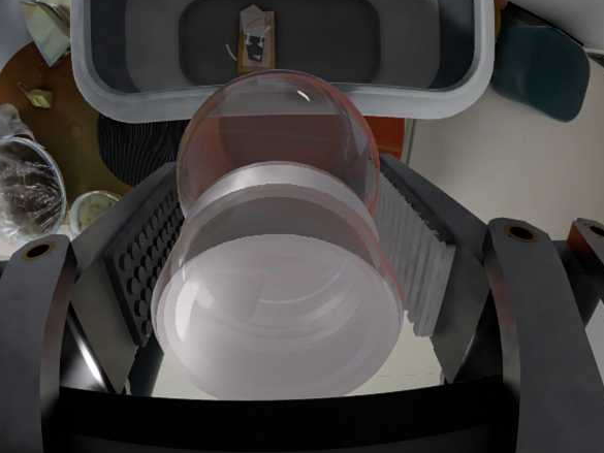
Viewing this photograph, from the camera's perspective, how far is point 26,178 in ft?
1.22

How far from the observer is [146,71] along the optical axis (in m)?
0.29

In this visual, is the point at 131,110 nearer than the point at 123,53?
Yes

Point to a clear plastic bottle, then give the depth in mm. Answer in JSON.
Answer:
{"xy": [295, 295], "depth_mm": 35}

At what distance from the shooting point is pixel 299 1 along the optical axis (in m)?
0.38

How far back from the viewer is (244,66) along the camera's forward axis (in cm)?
39.9

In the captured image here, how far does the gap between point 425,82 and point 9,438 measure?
335 millimetres

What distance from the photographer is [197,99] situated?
18.4cm

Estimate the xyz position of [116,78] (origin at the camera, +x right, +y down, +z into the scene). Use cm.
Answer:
(-14.4, -12.0, 22.8)

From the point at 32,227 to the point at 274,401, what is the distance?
565mm

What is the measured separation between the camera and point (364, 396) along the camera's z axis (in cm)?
2.7

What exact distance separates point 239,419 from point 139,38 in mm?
345

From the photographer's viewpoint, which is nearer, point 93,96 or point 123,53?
point 93,96

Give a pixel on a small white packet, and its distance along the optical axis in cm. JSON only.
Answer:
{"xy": [253, 42], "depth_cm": 37.2}

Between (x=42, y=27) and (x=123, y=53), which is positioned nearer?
(x=123, y=53)

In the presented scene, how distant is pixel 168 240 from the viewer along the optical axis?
0.08m

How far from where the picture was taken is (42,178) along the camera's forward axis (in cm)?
38.8

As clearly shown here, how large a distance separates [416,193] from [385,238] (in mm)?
19

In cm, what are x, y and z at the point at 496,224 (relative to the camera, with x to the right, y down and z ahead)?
(3.0, -0.1, 4.7)
